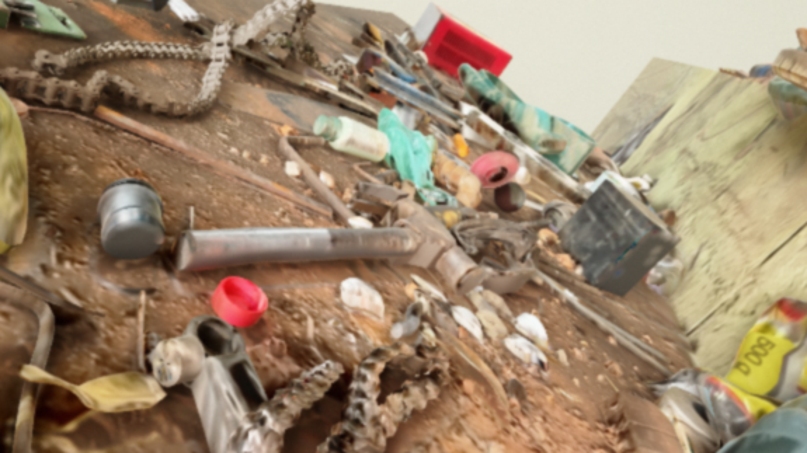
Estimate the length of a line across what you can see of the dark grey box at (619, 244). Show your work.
Physical size ~ 11.3 cm
Opposite edges: (579, 208), (649, 271)
Apparent size = sqrt((649 - 579)**2 + (271 - 208)**2) = 94 px
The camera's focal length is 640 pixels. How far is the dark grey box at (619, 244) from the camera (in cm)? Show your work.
Depth = focal length * physical size / apparent size = 640 * 11.3 / 94 = 76.9 cm
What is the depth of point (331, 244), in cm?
44.1
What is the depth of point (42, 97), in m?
0.424
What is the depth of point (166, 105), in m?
0.503
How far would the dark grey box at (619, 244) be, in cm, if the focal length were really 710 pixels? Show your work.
Depth = focal length * physical size / apparent size = 710 * 11.3 / 94 = 85.4 cm
